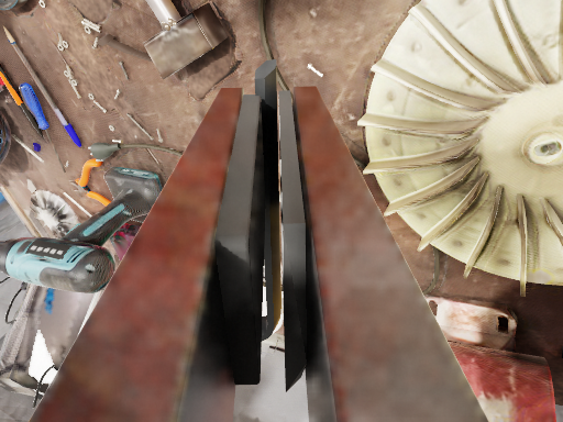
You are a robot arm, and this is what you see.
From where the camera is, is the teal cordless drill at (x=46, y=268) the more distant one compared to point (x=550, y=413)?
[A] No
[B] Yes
B
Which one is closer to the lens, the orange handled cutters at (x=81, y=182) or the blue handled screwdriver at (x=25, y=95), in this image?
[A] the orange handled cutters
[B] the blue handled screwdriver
B
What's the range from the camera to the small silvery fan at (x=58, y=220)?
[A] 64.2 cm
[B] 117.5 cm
A
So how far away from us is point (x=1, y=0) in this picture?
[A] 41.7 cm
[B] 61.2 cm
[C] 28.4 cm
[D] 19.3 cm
A
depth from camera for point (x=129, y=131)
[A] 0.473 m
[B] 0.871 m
A
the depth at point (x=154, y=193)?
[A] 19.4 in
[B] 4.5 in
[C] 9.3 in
A
